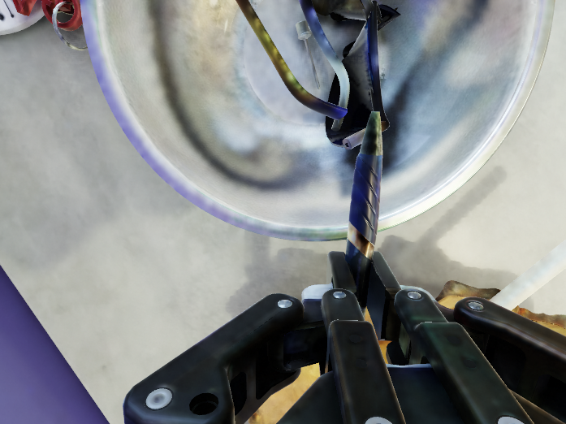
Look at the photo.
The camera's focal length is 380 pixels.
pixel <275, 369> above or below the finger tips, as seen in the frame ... below
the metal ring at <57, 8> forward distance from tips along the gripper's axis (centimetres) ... 9
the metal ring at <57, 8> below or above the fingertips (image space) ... above
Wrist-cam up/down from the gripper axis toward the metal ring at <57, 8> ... up
